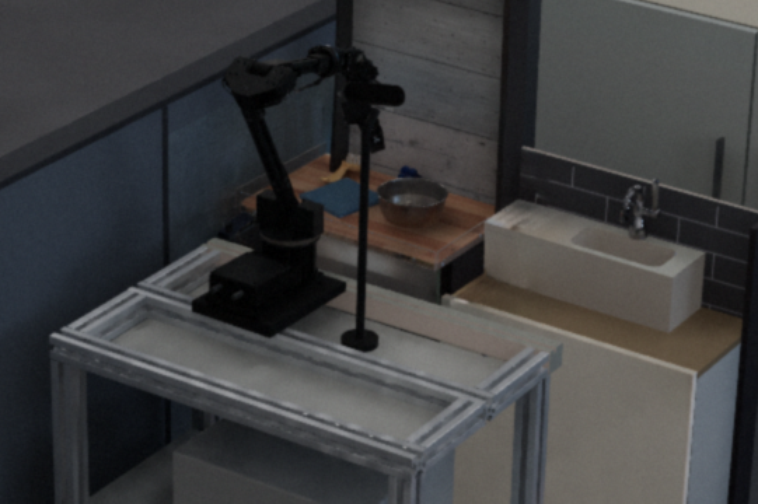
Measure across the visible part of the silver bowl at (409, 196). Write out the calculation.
True size ≈ 11.0 cm
Opposite edges: (378, 203), (445, 203)
Size in the image = 445 - 378 = 67 px
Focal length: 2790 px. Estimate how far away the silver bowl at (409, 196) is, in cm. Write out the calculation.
Distance from the camera = focal length × true size / size in the image = 2790 × 11.0 / 67 = 458.1 cm
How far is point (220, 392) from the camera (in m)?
4.07
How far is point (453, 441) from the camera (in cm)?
400.7
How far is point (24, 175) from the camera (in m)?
4.21
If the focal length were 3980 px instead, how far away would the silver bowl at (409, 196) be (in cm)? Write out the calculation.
Distance from the camera = focal length × true size / size in the image = 3980 × 11.0 / 67 = 653.4 cm
